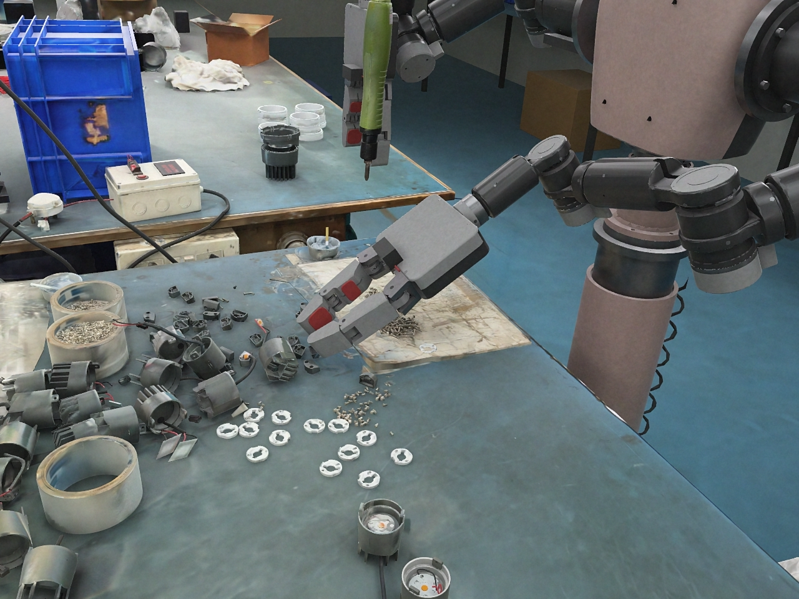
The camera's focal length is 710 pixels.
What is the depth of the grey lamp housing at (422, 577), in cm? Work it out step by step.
Real span ~ 4.3 cm
Edge pixels: (401, 577), (450, 577)
Apparent span = 450 - 401 = 49 px
Distance = focal length * real span / apparent span = 710 * 4.3 / 49 = 62.3 cm
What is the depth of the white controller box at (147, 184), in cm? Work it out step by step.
Real span ~ 17.8 cm
Edge pixels: (108, 191), (198, 177)
Apparent span = sqrt((198 - 108)**2 + (191 - 177)**2) = 91 px
Distance = focal length * real span / apparent span = 710 * 17.8 / 91 = 138.9 cm
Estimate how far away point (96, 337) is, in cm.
92.5
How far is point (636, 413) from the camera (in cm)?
129.9
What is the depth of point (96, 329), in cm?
94.8
